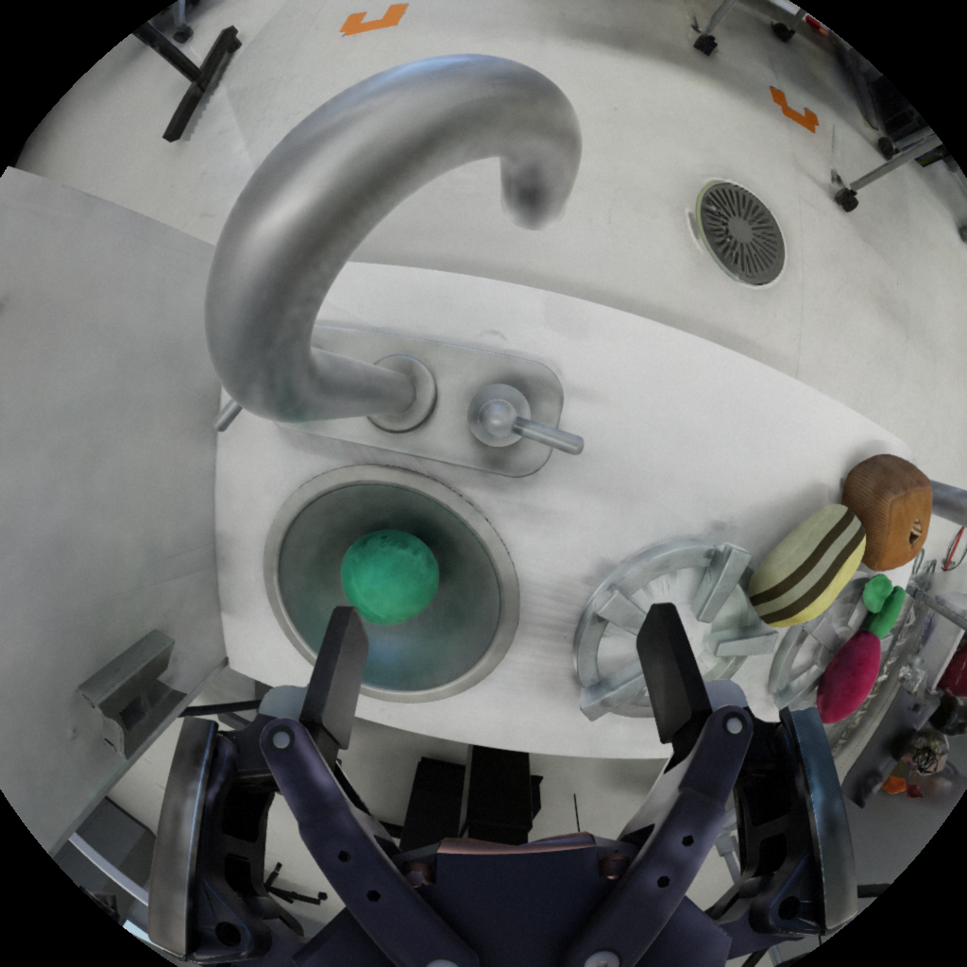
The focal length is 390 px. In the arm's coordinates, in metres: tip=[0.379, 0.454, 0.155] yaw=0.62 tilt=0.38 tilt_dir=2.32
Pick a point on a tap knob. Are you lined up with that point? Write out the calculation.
Tap knob: pixel (496, 419)
Spot straight below the gripper: (507, 514)
Offset right in the picture ≈ -0.005 m
Offset up in the picture ≈ 0.053 m
Picture right, in the arm's axes = (cos(yaw), sin(yaw)) = (cos(0.62), sin(0.62)) = (0.814, 0.581)
Picture up, in the arm's axes = (-sin(yaw), cos(yaw)) = (-0.581, 0.814)
Move = offset right · picture right + offset up · picture up = -0.005 · (0.814, 0.581) + 0.053 · (-0.581, 0.814) = (-0.035, 0.040) m
Goal = tip + move = (0.379, 0.454) + (-0.035, 0.040) = (0.344, 0.494) m
Distance to move = √((-0.035)² + 0.040²) = 0.053 m
Lined up (within 0.02 m)? 0.053 ≥ 0.02, so no
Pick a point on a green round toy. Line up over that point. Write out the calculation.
Green round toy: pixel (396, 559)
Spot straight below the gripper: (507, 514)
Offset right in the picture ≈ -0.065 m
Offset up in the picture ≈ -0.032 m
Picture right, in the arm's axes = (cos(yaw), sin(yaw)) = (cos(0.62), sin(0.62)) = (0.814, 0.581)
Picture up, in the arm's axes = (-sin(yaw), cos(yaw)) = (-0.581, 0.814)
Move = offset right · picture right + offset up · picture up = -0.065 · (0.814, 0.581) + (-0.032) · (-0.581, 0.814) = (-0.034, -0.064) m
Goal = tip + move = (0.379, 0.454) + (-0.034, -0.064) = (0.345, 0.390) m
Distance to move = √((-0.034)² + (-0.064)²) = 0.072 m
Already lined up (within 0.02 m)? 0.072 ≥ 0.02, so no
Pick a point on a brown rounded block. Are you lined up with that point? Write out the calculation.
Brown rounded block: pixel (882, 492)
Spot straight below the gripper: (507, 514)
Offset right in the picture ≈ 0.234 m
Offset up in the picture ≈ 0.022 m
Picture right, in the arm's axes = (cos(yaw), sin(yaw)) = (cos(0.62), sin(0.62)) = (0.814, 0.581)
Picture up, in the arm's axes = (-sin(yaw), cos(yaw)) = (-0.581, 0.814)
Move = offset right · picture right + offset up · picture up = 0.234 · (0.814, 0.581) + 0.022 · (-0.581, 0.814) = (0.178, 0.154) m
Goal = tip + move = (0.379, 0.454) + (0.178, 0.154) = (0.557, 0.608) m
Distance to move = √(0.178² + 0.154²) = 0.235 m
Lined up (within 0.02 m)? 0.235 ≥ 0.02, so no
